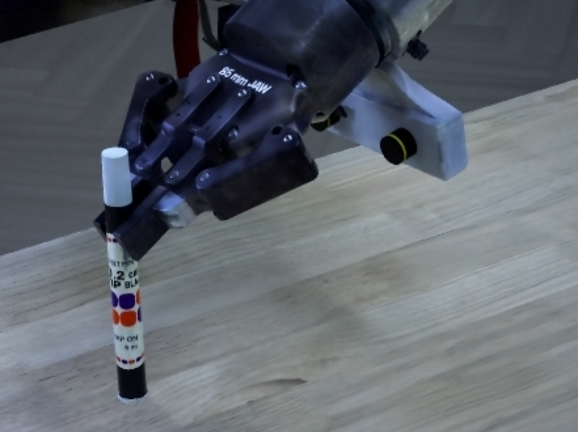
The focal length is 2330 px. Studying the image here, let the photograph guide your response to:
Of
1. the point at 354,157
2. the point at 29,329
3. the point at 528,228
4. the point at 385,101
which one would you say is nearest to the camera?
the point at 385,101

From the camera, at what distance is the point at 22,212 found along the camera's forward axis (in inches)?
120.35

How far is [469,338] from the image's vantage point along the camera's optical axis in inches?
53.92

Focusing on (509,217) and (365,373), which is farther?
(509,217)

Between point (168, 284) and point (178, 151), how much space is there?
0.219 m

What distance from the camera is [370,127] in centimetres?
131.1

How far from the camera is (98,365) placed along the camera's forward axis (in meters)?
1.352

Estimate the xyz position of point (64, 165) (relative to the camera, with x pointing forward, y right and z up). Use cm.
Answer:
(318.0, -30.6, 6.9)

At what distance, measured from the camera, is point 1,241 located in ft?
9.796

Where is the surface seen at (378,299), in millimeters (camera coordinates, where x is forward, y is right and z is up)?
(1414, 54, -51)

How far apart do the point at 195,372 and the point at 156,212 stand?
0.166m

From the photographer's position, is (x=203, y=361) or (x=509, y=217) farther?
(x=509, y=217)

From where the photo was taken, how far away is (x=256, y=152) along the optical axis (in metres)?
1.193

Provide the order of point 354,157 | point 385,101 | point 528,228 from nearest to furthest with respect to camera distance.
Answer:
1. point 385,101
2. point 528,228
3. point 354,157

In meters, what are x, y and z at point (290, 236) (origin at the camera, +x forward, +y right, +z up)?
(1.489, 0.001, -0.013)

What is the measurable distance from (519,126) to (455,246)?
0.185m

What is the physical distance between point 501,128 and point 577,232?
160mm

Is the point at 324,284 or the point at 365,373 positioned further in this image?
the point at 324,284

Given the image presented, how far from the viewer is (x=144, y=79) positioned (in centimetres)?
126.9

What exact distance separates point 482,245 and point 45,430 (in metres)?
0.330

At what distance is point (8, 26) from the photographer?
168.2 centimetres

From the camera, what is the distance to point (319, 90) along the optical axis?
122.3 cm

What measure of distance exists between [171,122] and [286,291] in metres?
0.227
